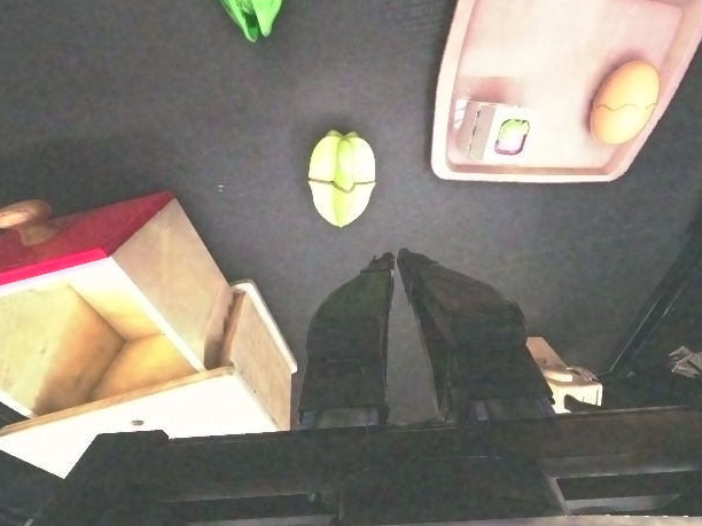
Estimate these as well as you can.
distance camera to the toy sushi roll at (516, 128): 19.2 cm
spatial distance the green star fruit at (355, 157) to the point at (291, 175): 6.3 cm
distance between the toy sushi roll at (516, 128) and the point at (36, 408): 37.9 cm
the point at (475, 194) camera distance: 26.9 cm
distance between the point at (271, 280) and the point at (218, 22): 20.0 cm
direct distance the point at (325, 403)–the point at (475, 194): 26.1 cm
